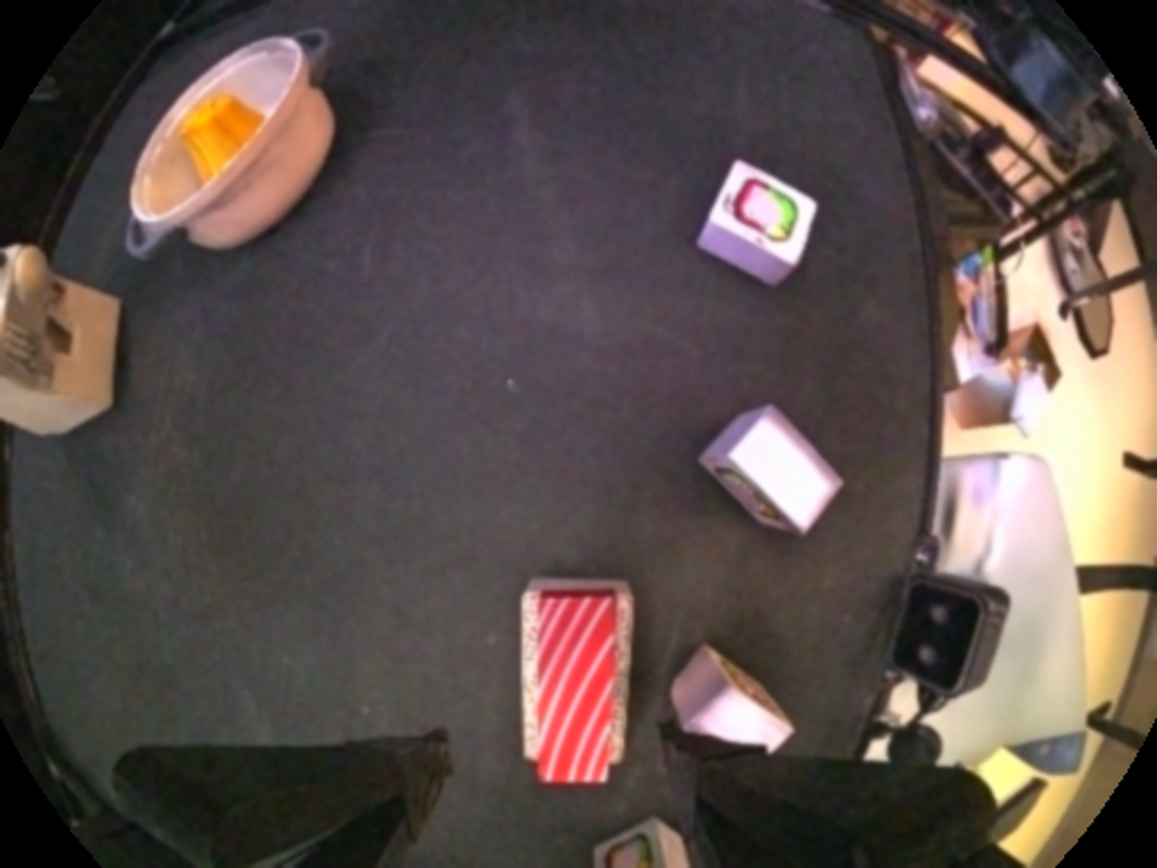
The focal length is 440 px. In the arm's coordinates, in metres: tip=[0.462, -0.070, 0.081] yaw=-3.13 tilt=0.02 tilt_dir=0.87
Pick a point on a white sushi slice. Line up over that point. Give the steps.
White sushi slice: at (792, 466)
Going straight down, the gripper lands at: (561, 682)
Error right in the image ≈ 0.072 m
Error up in the image ≈ 0.070 m
Image right, in the arm's axes = (cos(yaw), sin(yaw)) = (cos(-3.13), sin(-3.13)) = (-1.000, -0.012)
Image up, in the arm's axes = (-sin(yaw), cos(yaw)) = (0.012, -1.000)
Move = error right × image right + error up × image up = 0.072 × (-1.000, -0.012) + 0.070 × (0.012, -1.000) = (-0.071, -0.071) m
New position = tip + move = (0.462, -0.070) + (-0.071, -0.071) = (0.391, -0.141) m
Distance to move = √((-0.071)² + (-0.071)²) = 0.100 m
Already lined up (within 0.02 m)? 0.100 ≥ 0.02, so no
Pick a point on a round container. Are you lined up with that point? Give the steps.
Round container: at (263, 200)
Going straight down, the gripper lands at: (561, 682)
Error right in the image ≈ -0.141 m
Error up in the image ≈ 0.193 m
Image right, in the arm's axes = (cos(yaw), sin(yaw)) = (cos(-3.13), sin(-3.13)) = (-1.000, -0.012)
Image up, in the arm's axes = (-sin(yaw), cos(yaw)) = (0.012, -1.000)
Move = error right × image right + error up × image up = -0.141 × (-1.000, -0.012) + 0.193 × (0.012, -1.000) = (0.143, -0.191) m
New position = tip + move = (0.462, -0.070) + (0.143, -0.191) = (0.605, -0.261) m
Distance to move = √(0.143² + (-0.191)²) = 0.239 m
Lined up (within 0.02 m)? 0.239 ≥ 0.02, so no
